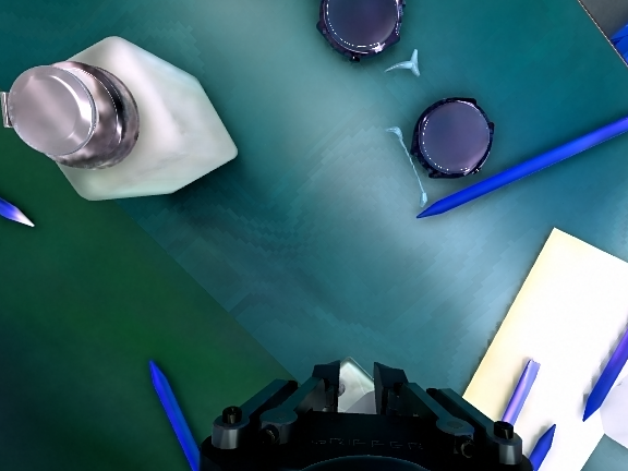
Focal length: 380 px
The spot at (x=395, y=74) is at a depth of 231 mm.
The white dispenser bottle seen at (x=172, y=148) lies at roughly 171 mm from the camera.
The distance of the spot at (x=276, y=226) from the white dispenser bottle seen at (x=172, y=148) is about 97 mm.
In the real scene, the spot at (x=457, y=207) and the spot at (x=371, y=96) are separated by 89 mm, point to point.
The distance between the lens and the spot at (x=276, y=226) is 255 mm.
